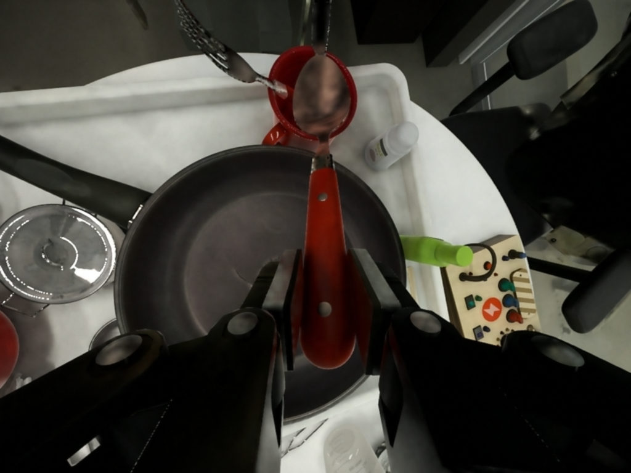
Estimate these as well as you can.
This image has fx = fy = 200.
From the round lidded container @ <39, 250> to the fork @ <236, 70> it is 25cm.
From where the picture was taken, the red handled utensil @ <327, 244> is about 8cm away.
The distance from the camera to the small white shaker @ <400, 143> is 23cm.
